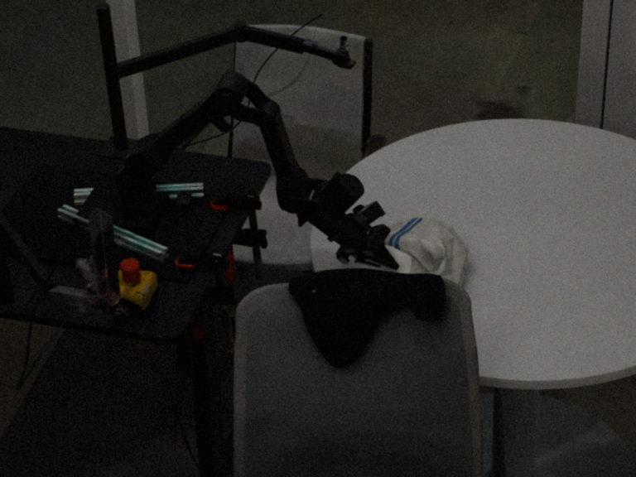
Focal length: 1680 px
Camera-to-spot at [235, 433] range in m? Roughly is fine.
Answer:
3.0 meters
Camera-to-black cloth at [334, 311] range in m? Roughly is fine.
Answer:
3.0 meters
Camera-to-spot at [140, 361] range in m? Roughly is fine.
Answer:
4.4 meters
Camera-to-spot at [338, 379] range in m? Roughly is fine.
Answer:
3.1 meters
